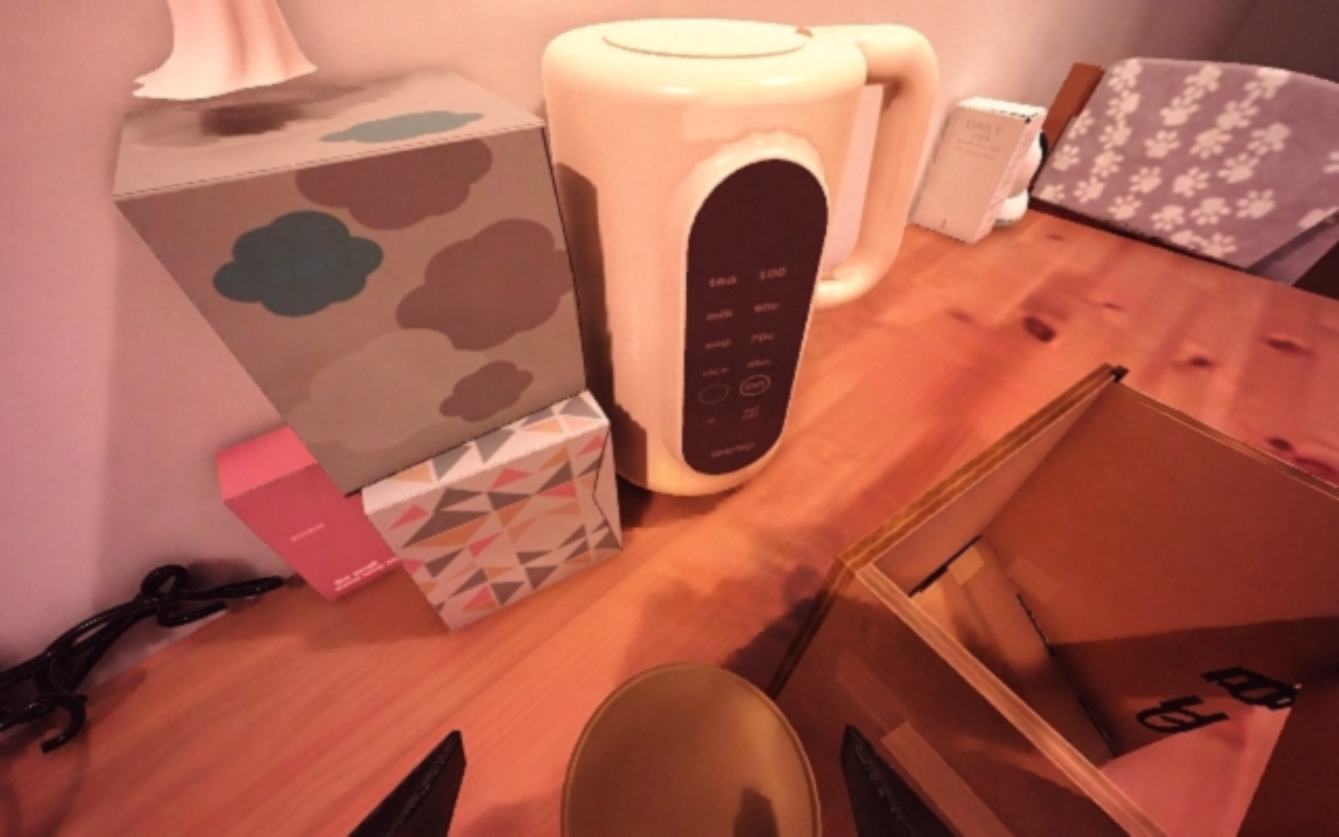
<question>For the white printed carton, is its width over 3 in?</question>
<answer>yes</answer>
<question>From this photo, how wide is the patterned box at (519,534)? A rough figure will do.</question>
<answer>~4 in</answer>
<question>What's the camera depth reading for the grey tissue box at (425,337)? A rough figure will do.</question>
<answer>~7 in</answer>
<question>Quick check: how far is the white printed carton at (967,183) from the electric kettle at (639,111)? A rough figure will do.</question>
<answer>~24 in</answer>
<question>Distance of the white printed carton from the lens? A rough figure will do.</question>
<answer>~24 in</answer>
